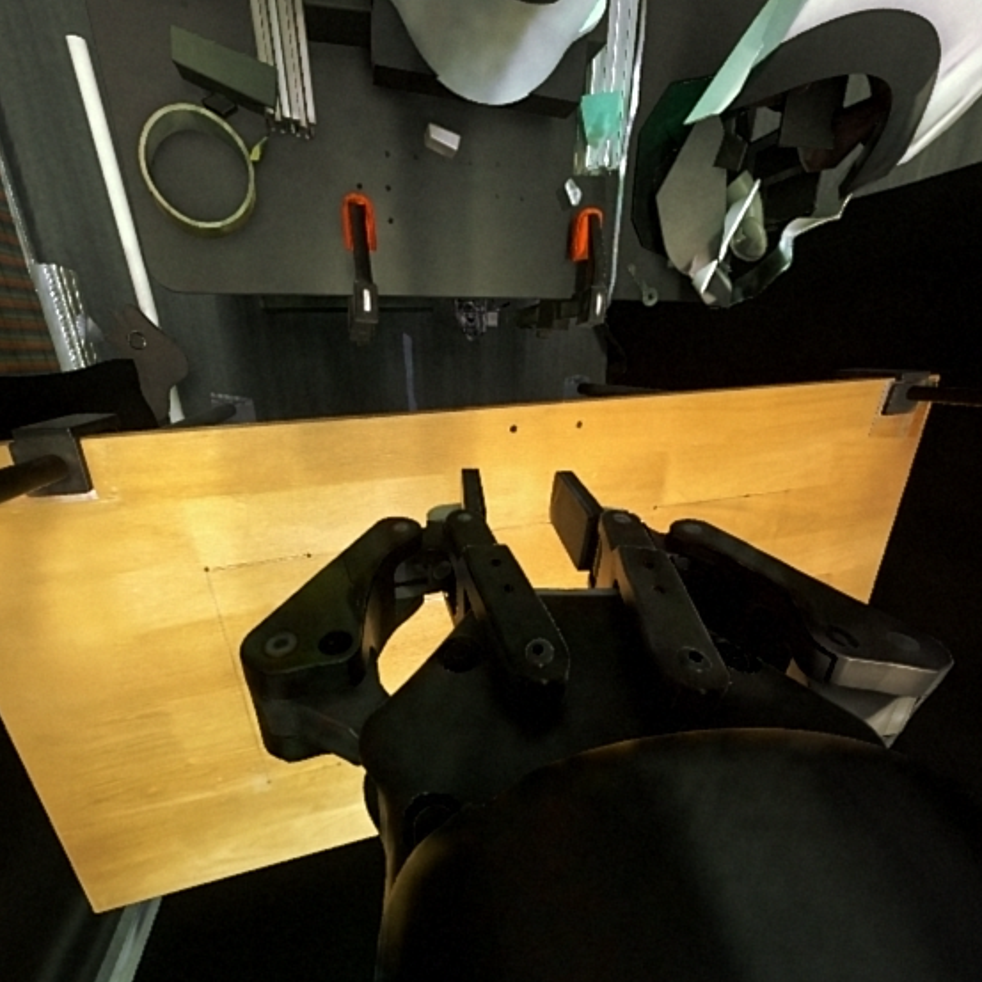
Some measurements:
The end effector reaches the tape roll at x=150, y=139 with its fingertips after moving 25.1 centimetres left, 17.7 centimetres up and 27.8 centimetres forward.
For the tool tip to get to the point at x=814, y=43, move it 24.2 centimetres right, 22.9 centimetres up and 25.5 centimetres forward.
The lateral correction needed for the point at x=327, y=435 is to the left.
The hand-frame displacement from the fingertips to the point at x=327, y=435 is 14.1 centimetres left, 6.1 centimetres down and 26.6 centimetres forward.
